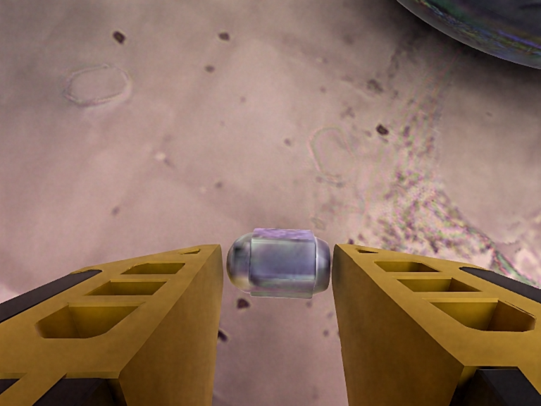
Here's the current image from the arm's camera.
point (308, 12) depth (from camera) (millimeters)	180
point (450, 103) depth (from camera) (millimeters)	169
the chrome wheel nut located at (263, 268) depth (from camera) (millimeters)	79
